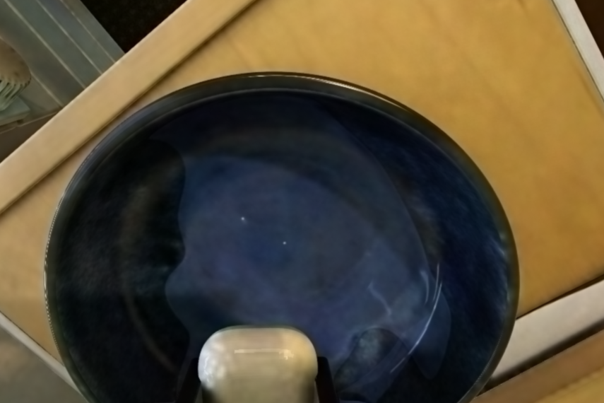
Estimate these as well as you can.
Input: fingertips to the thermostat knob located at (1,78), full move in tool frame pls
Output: left by 20.2 centimeters, then up by 15.3 centimeters, then forward by 13.8 centimeters
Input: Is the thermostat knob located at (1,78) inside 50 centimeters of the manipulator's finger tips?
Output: yes
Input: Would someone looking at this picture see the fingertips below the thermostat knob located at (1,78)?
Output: yes
